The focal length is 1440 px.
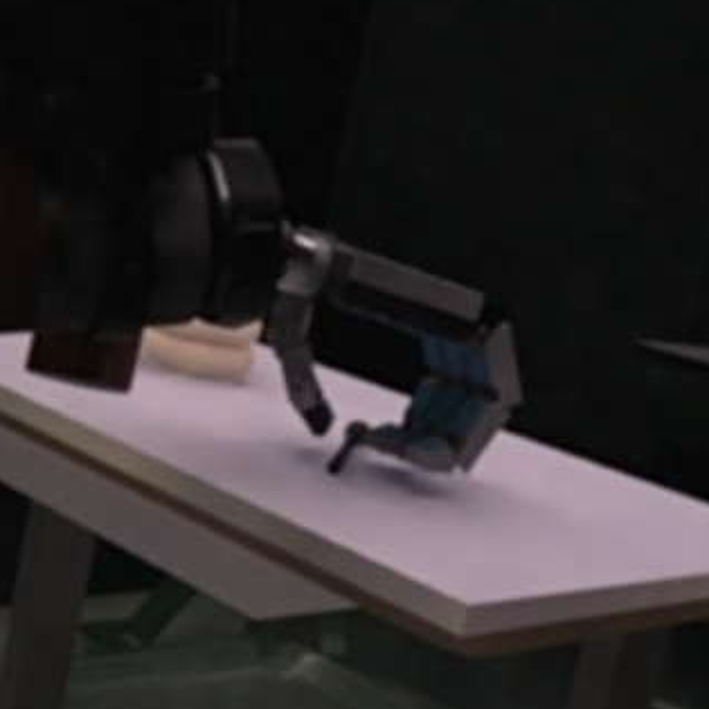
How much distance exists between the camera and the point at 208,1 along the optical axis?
0.604 meters

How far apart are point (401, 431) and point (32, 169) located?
0.526 m

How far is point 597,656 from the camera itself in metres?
1.038

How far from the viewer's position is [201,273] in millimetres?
650

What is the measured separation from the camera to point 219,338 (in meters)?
1.314

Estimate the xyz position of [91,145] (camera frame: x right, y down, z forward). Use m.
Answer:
(-0.111, -0.088, 0.607)

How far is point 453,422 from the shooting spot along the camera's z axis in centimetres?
107.0

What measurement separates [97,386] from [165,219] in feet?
0.922

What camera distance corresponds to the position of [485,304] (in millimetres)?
1037

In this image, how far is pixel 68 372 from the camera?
878 millimetres

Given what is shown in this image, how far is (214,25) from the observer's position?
0.613m

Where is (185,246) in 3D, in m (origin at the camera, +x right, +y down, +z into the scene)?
(-0.075, -0.048, 0.643)

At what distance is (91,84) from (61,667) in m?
1.068

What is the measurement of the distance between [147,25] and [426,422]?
21.82 inches

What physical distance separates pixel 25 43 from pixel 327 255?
16.49 inches

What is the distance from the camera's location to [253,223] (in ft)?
2.156

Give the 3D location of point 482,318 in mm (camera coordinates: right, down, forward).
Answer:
(92, -26, 1038)

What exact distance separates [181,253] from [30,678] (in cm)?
100.6
